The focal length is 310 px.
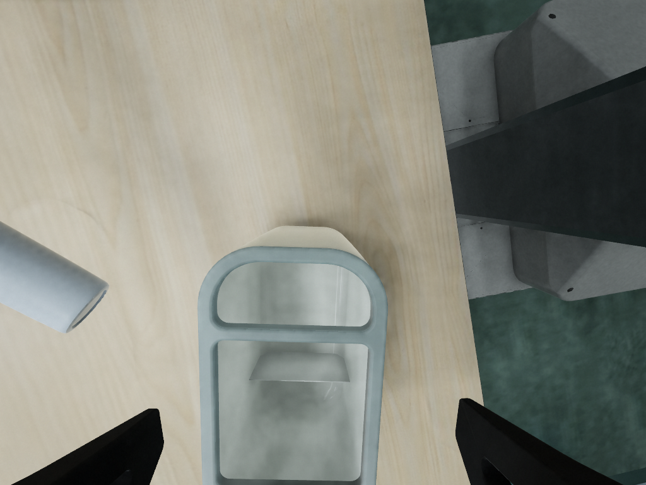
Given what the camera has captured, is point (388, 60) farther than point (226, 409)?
Yes

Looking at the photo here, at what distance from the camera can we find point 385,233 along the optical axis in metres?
0.236

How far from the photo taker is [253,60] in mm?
216

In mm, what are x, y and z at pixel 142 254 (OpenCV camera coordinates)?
(-139, 9, 236)

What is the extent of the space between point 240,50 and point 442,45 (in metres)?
0.504

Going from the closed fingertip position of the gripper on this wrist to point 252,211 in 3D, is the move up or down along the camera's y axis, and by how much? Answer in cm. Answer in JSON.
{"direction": "up", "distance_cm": 7.7}

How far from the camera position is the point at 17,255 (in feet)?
0.375

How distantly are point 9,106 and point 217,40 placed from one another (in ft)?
0.513

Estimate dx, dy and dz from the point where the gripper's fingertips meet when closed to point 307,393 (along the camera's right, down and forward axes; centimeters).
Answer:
(-0.9, 7.0, 16.0)

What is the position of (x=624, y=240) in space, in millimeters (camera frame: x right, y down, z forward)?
(228, -2, 233)

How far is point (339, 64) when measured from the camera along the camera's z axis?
8.56 inches

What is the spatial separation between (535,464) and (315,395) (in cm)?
21.5

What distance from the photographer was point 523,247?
587 millimetres

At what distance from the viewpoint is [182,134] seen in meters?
0.223

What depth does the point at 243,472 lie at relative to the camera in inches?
7.16

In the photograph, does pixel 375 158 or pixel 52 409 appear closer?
pixel 375 158

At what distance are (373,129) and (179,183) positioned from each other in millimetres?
148

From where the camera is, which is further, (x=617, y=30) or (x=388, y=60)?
(x=617, y=30)

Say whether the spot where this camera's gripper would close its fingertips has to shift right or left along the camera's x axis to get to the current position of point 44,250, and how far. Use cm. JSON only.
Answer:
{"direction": "left", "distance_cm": 10.7}

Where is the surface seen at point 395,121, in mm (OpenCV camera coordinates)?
(53, -88, 224)

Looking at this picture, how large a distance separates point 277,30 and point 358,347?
8.59 inches

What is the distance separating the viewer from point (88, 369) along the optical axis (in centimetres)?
25.0

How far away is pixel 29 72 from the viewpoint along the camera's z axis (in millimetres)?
216

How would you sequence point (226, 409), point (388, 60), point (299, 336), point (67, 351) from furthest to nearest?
point (67, 351) > point (388, 60) > point (226, 409) > point (299, 336)

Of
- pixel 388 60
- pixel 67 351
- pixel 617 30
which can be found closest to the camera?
pixel 388 60

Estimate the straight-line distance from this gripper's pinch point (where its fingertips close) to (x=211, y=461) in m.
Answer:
0.076

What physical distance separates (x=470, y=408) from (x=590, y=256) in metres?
0.531
